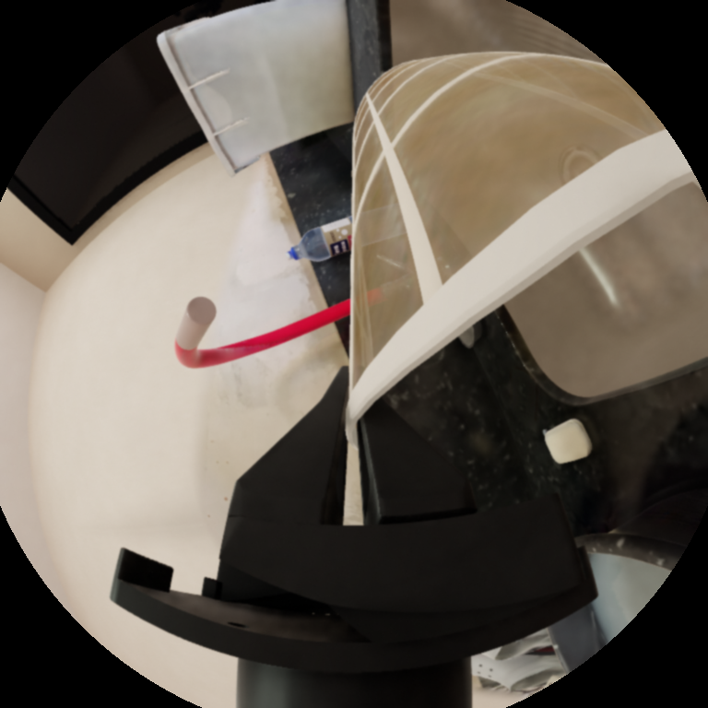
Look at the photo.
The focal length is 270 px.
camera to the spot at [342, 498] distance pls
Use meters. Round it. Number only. 0.09
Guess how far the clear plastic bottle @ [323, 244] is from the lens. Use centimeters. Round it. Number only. 41
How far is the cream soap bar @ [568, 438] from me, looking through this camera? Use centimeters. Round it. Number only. 20
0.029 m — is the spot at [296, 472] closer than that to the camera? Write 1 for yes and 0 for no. 0
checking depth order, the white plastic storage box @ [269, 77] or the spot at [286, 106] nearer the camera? white plastic storage box @ [269, 77]
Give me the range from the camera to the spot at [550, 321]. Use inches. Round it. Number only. 11
